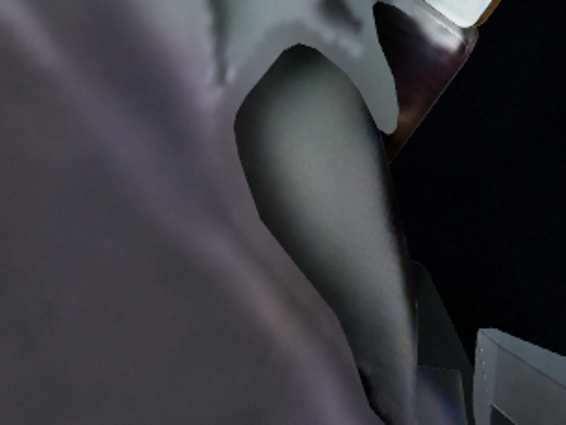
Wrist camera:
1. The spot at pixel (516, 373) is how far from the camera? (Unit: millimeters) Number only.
156
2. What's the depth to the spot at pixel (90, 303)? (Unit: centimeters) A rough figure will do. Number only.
31
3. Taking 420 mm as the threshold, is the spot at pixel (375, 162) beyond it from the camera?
No
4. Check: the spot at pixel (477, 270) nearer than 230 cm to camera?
Yes
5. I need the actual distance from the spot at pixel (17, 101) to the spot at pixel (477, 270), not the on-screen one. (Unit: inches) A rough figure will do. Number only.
34
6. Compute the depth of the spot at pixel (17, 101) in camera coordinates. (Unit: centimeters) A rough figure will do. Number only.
30
